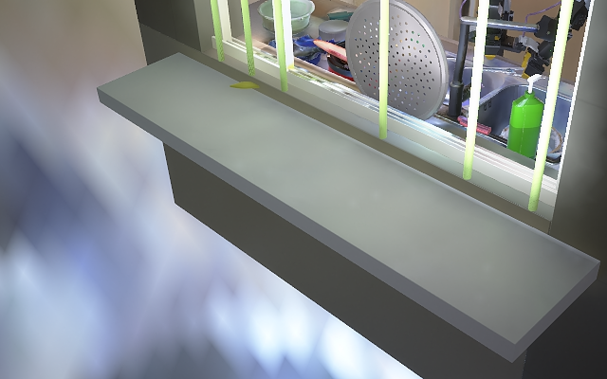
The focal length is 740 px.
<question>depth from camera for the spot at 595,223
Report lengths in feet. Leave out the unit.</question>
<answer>5.6</answer>
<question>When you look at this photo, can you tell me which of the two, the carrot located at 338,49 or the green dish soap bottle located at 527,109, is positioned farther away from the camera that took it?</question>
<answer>carrot</answer>
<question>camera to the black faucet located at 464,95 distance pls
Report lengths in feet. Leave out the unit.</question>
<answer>7.9</answer>
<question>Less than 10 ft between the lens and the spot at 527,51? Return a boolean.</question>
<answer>true</answer>
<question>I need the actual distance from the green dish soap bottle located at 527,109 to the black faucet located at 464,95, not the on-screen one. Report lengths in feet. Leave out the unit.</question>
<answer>1.1</answer>
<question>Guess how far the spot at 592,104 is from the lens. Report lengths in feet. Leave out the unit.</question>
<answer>5.2</answer>
